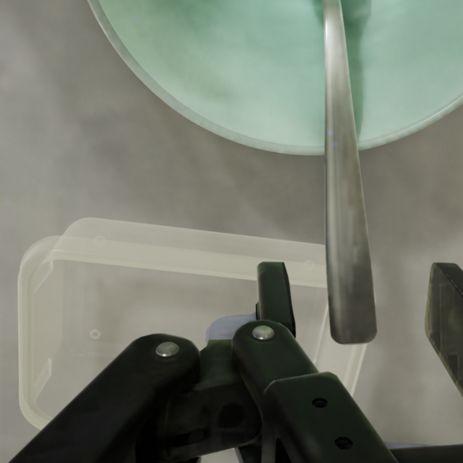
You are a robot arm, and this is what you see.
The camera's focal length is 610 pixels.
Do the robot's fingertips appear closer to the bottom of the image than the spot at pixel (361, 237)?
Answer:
Yes.
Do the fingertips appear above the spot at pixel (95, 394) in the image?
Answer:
Yes.
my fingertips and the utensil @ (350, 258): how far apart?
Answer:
Around 3.5 cm to the utensil @ (350, 258).
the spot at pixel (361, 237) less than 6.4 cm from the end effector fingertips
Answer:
Yes.
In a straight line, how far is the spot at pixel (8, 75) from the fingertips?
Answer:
Distance is 18.5 cm.
